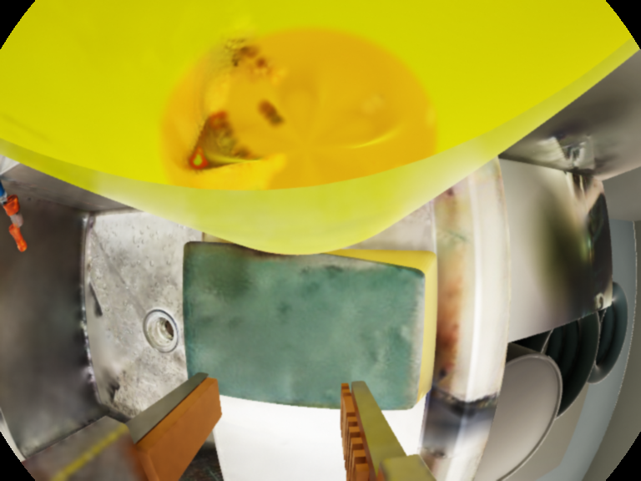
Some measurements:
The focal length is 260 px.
<question>Compute the distance along the gripper's forward axis from the finger tips to the spot at x=281, y=331. Report lengths in centimetres. A rough figure will do. Format: JSON</question>
<answer>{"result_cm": 5}</answer>
<question>how far left or right do the fingers have to go to be in line with the spot at x=368, y=132
Report lengths in centimetres. A rough figure will do. Format: JSON Positive means right.</question>
<answer>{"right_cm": 4}</answer>
<question>How far should the fingers shift up or down, in the wrist frame, to be in line with the spot at x=162, y=133 (centimetres)? A rough figure will do. Format: JSON Use signs: + is up.</question>
<answer>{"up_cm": 10}</answer>
<question>What is the lateral distance, with direction, from the gripper tips to the spot at x=162, y=133 (centimetres)? A rough figure will do. Format: JSON Positive means right.</question>
<answer>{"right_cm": -6}</answer>
